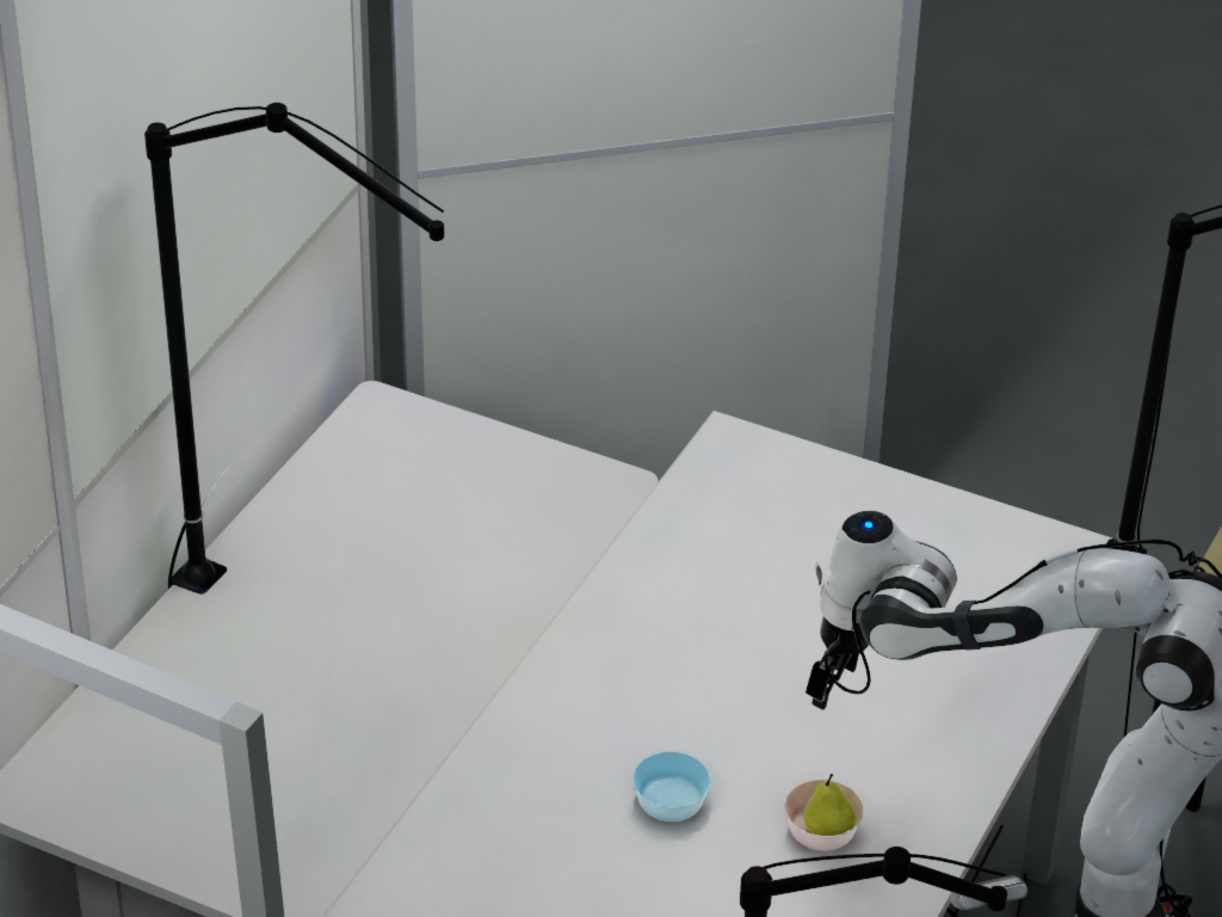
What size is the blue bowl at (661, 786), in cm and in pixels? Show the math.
Physical size: about 11.8 cm
Opposite edges: (637, 797), (708, 773)
Size in the image = sqrt((708 - 637)^2 + (797 - 773)^2) = 75 px
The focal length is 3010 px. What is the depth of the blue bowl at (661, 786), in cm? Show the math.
Distance from the camera = focal length * physical size / size in the image = 3010 * 11.8 / 75 = 473.6 cm
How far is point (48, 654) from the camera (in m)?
2.992
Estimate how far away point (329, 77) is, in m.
5.093
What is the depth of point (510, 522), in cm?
509.9
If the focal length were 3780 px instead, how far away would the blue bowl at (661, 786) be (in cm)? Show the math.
Distance from the camera = focal length * physical size / size in the image = 3780 * 11.8 / 75 = 594.7 cm
